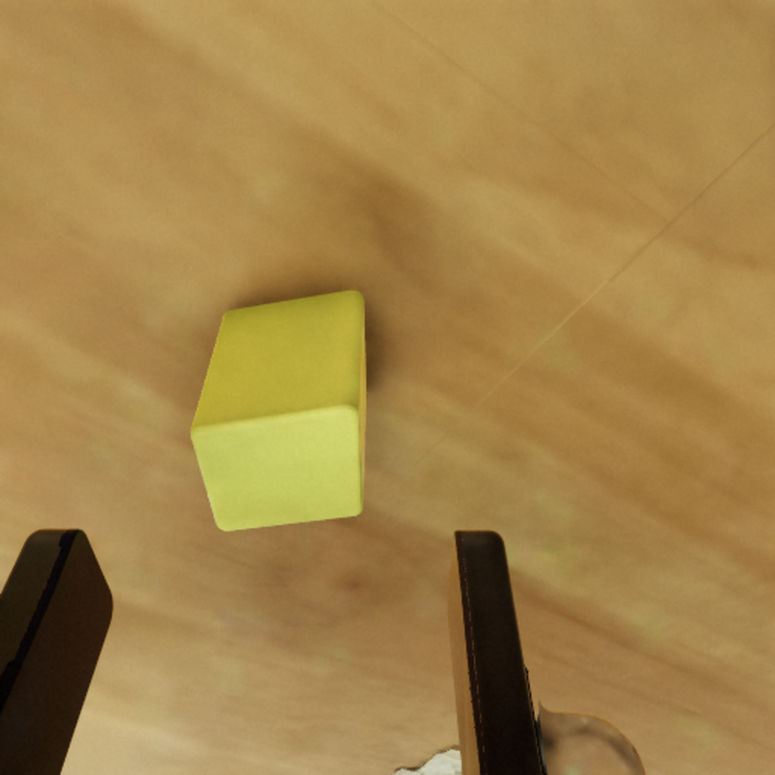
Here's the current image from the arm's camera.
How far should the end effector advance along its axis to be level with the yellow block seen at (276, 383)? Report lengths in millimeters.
Looks like 24 millimeters.
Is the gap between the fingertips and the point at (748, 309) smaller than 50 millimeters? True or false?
False.
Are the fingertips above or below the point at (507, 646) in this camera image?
The fingertips appear above the point at (507, 646) in the camera image.
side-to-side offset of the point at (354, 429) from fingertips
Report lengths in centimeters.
Something like 1.2 centimeters right.
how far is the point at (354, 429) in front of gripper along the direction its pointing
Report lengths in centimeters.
About 1.5 centimeters.
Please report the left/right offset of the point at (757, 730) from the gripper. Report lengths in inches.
Maybe 6.1 inches right.
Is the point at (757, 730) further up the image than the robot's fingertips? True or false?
False.
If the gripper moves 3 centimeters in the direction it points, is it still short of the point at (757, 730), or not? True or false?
True.
